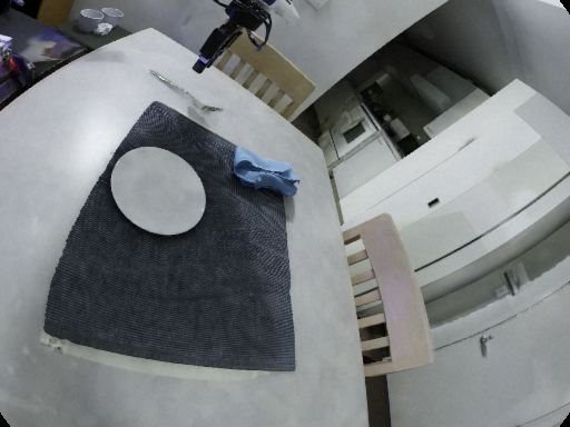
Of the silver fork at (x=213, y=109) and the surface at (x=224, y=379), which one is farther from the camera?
The silver fork at (x=213, y=109) is farther.

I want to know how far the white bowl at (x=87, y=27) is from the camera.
Approximately 23.7 inches.

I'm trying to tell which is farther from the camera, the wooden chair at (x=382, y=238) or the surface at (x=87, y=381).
The wooden chair at (x=382, y=238), I'd say.

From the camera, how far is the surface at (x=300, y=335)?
Looks like 13.7 inches.

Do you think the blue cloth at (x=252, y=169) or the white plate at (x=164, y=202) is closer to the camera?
The white plate, I think.

